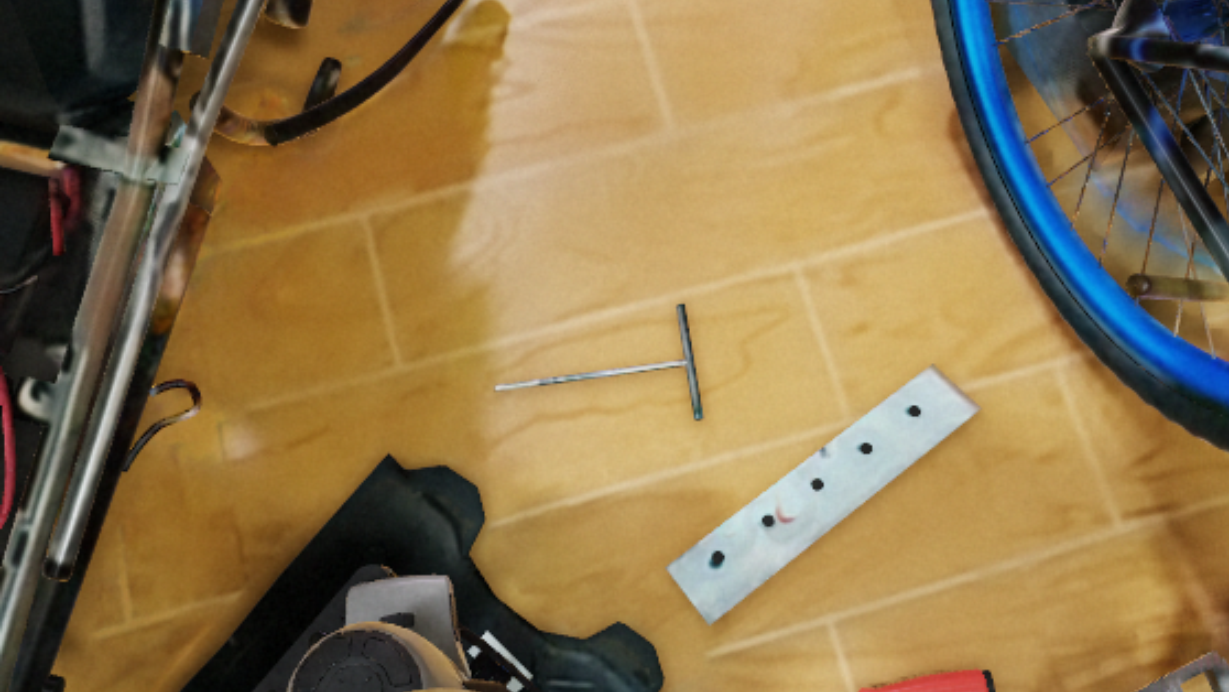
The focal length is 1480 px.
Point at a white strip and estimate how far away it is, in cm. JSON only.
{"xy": [774, 545], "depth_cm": 119.8}
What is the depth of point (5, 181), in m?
0.937
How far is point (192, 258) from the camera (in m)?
1.046
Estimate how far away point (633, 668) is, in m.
1.154
